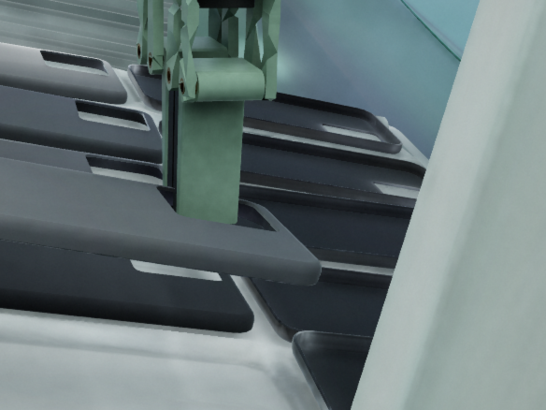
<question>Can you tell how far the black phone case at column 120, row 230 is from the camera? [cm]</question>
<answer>47.7</answer>
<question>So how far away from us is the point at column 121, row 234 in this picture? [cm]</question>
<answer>47.4</answer>
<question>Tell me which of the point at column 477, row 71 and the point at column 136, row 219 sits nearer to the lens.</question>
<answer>point at column 477, row 71</answer>
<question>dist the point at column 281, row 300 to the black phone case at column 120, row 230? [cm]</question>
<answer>19.3</answer>
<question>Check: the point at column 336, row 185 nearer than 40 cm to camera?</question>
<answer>nope</answer>
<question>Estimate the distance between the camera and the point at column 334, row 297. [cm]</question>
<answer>67.8</answer>
